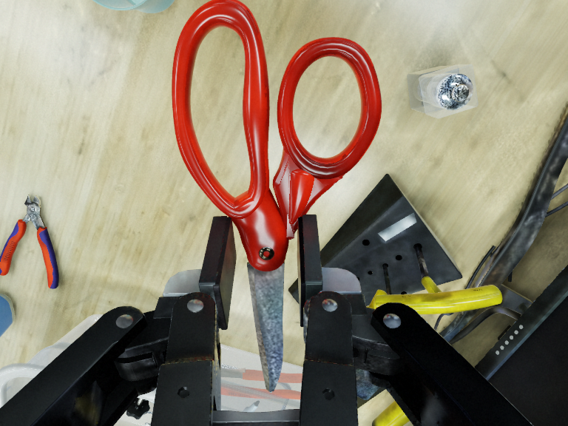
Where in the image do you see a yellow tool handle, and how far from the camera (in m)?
(487, 298), 0.312 m

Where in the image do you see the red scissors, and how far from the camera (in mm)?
(269,223), 142 mm

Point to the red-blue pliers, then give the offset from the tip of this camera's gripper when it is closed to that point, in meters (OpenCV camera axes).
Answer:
(20, 231), offset (-0.321, 0.013, 0.314)

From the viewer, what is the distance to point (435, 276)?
1.422ft

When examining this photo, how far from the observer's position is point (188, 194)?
45.1cm

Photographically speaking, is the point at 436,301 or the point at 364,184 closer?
the point at 436,301

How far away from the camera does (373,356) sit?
105 mm

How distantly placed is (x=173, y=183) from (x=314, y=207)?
172 millimetres

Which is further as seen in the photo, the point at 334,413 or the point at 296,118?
the point at 296,118

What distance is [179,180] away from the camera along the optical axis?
44.5 centimetres

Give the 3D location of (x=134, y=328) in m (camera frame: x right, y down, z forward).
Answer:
(-0.041, 0.031, 0.101)

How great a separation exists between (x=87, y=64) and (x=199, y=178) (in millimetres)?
352

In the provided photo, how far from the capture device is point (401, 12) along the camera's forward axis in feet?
1.227

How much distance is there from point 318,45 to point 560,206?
0.450 meters

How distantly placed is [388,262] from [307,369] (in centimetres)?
36.9

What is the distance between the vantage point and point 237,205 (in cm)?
13.9

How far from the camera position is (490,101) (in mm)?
402

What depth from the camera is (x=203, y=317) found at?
0.345ft

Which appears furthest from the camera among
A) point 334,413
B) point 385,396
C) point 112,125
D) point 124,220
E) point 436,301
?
point 385,396

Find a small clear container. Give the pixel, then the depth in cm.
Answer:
[444, 97], 32.5 cm

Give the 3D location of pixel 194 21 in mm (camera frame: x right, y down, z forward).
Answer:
(-29, -61, 119)
